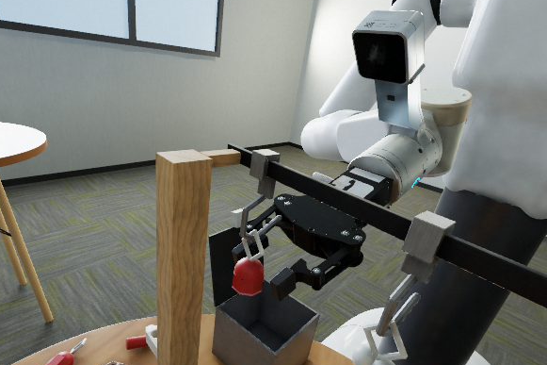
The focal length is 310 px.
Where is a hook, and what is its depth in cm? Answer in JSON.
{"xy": [428, 229], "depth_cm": 12.3}
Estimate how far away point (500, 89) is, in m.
0.465
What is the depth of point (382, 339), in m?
0.784
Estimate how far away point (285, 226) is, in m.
0.273
